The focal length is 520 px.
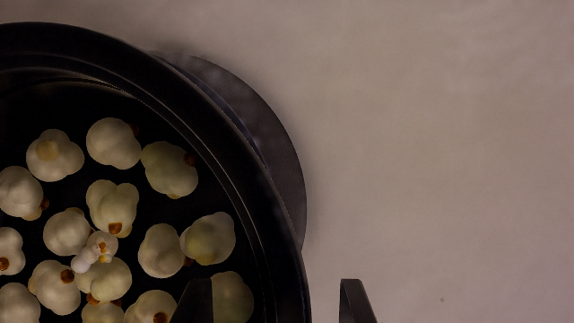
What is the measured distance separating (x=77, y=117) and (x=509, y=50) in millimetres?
182

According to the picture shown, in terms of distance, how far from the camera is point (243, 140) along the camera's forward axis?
0.478 feet

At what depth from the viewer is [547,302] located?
227 mm

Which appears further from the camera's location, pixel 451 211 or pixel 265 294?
pixel 451 211

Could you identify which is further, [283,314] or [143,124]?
[143,124]

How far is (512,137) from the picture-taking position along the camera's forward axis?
0.720ft

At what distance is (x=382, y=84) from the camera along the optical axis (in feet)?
0.75

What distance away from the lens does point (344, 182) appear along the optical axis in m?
0.24

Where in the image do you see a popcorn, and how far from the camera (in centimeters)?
[48, 277], 21.1 centimeters

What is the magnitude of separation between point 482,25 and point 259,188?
132 millimetres

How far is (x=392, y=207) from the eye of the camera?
0.780ft

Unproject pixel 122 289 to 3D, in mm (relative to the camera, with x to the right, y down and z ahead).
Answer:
(-65, 50, 202)

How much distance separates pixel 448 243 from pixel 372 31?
0.10m

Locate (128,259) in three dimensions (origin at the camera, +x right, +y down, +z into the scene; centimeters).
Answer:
(-6.7, 4.1, 21.7)

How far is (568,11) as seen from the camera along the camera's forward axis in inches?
8.12

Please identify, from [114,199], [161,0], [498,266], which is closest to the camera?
[114,199]

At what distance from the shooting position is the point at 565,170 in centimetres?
21.6

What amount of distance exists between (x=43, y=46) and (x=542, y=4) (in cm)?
18.7
